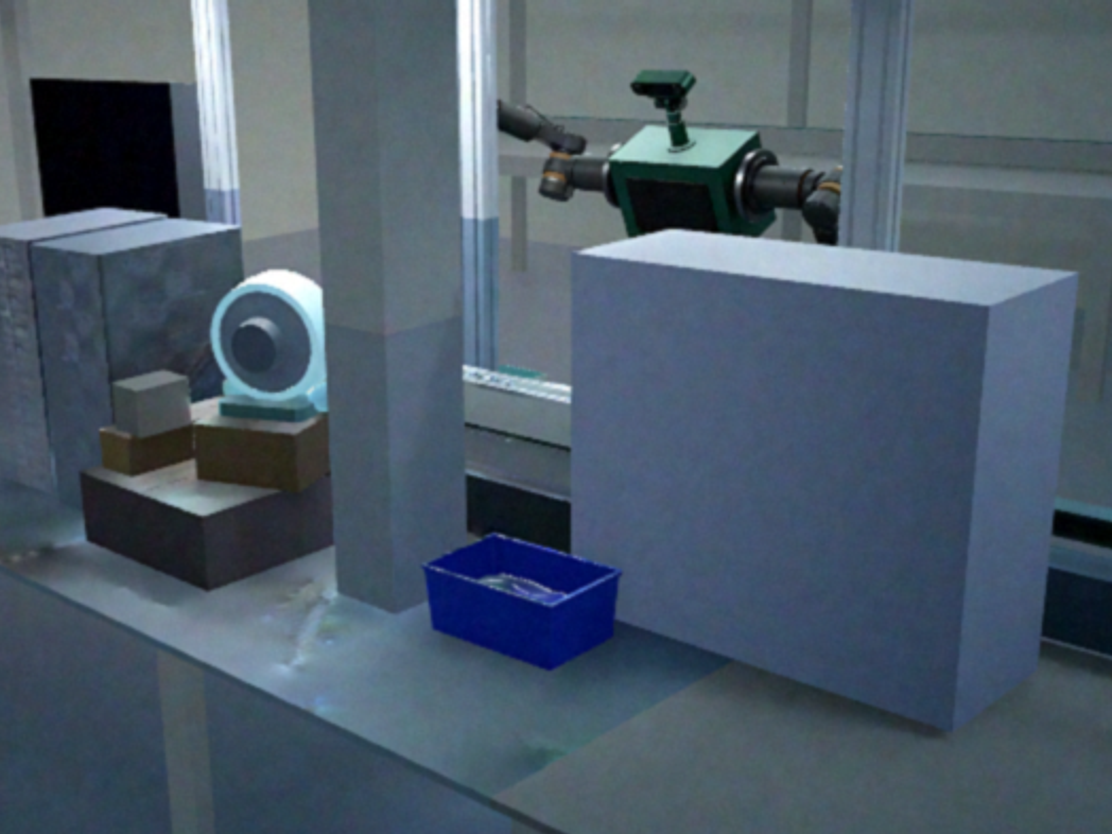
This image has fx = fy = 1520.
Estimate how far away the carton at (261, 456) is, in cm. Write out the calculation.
Physical size ≈ 12.0 cm
Opposite edges: (261, 488), (262, 420)
Size in pixels = √((262 - 261)² + (488 - 420)²) = 68 px
Depth = focal length × physical size / size in pixels = 1520 × 12.0 / 68 = 268.2 cm
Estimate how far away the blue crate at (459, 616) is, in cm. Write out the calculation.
Physical size ≈ 30.2 cm
Opposite edges: (424, 573), (612, 628)
Size in pixels = √((612 - 424)² + (628 - 573)²) = 196 px
Depth = focal length × physical size / size in pixels = 1520 × 30.2 / 196 = 234.2 cm
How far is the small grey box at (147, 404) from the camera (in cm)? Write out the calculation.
Physical size ≈ 14.1 cm
Opposite edges: (114, 407), (190, 401)
Size in pixels = √((190 - 114)² + (407 - 401)²) = 76 px
Depth = focal length × physical size / size in pixels = 1520 × 14.1 / 76 = 282.0 cm
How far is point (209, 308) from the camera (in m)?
3.004
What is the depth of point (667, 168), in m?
3.565
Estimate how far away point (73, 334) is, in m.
2.907
